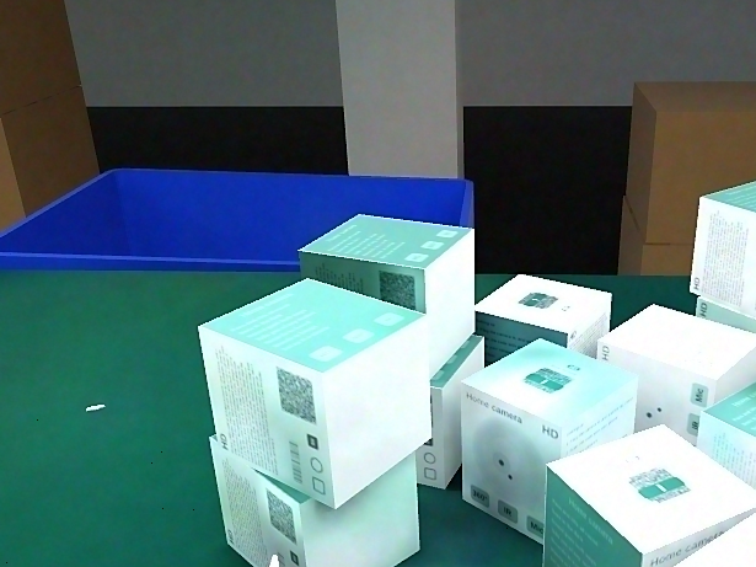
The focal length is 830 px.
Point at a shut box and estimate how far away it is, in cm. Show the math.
Position in the image: (358, 395)
Endpoints: (212, 412), (428, 375)
Apparent span = sqrt((428 - 212)**2 + (412 - 375)**2) = 219 px
Actual span ~ 13.1 cm
Distance from the camera = focal length * actual span / apparent span = 830 * 13.1 / 219 = 49.6 cm
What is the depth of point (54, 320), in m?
0.89
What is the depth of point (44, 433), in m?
0.69
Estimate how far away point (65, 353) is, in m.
0.82
